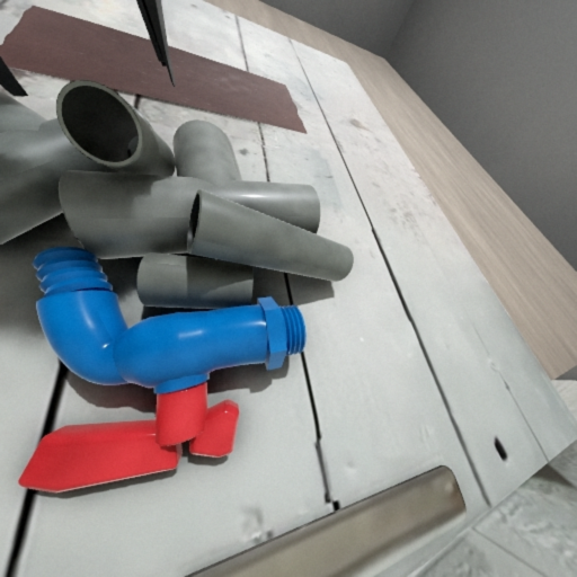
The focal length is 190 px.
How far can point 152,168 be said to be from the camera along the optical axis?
7.5 cm

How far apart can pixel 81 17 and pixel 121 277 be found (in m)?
0.255

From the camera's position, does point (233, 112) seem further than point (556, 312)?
No

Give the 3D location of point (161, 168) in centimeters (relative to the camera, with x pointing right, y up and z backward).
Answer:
(-5.6, 5.3, -8.1)

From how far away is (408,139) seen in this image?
1019mm

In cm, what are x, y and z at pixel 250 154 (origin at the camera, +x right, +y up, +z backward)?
(-2.9, 10.4, -14.4)

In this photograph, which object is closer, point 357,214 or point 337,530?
point 337,530

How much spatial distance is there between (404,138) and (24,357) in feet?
4.768

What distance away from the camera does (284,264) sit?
7.8 centimetres

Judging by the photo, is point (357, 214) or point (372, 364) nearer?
point (372, 364)

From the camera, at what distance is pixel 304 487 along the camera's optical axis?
7.0 centimetres

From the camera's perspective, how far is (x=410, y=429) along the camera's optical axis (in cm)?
9.1

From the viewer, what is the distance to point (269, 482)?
68 mm

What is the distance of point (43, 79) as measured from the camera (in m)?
0.116

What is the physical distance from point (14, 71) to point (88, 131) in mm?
131

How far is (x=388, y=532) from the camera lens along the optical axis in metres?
0.070

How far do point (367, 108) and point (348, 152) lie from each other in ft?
0.482

